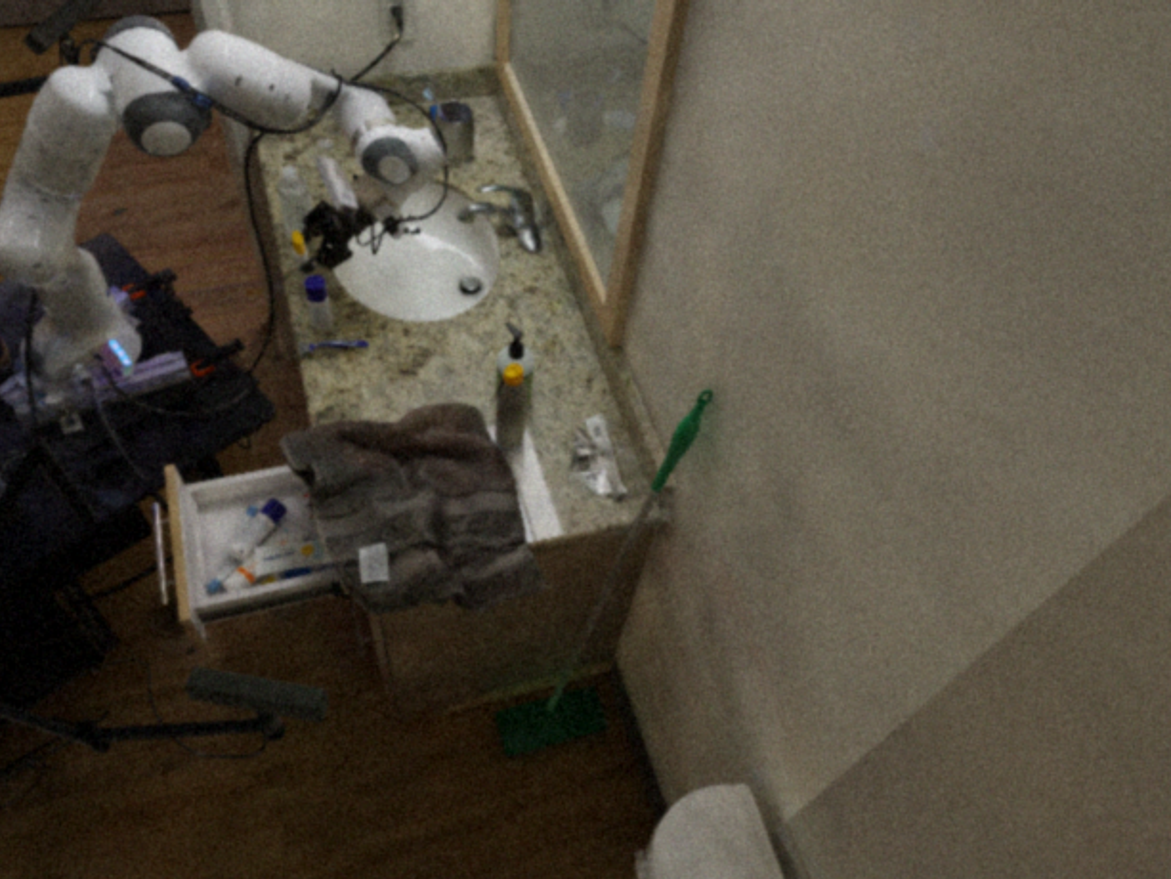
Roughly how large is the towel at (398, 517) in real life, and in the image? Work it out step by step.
Physical size ≈ 33.6 cm
Edges: (321, 544), (513, 479)
Size in the image = √((513 − 321)² + (544 − 479)²) = 203 px
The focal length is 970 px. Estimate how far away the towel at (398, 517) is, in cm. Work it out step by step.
Depth = focal length × physical size ÷ size in the image = 970 × 33.6 ÷ 203 = 160.6 cm
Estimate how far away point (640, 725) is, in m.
2.204
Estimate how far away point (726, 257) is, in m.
1.269
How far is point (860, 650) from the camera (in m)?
1.134
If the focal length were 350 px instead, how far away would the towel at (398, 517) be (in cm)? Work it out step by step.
Depth = focal length × physical size ÷ size in the image = 350 × 33.6 ÷ 203 = 57.9 cm
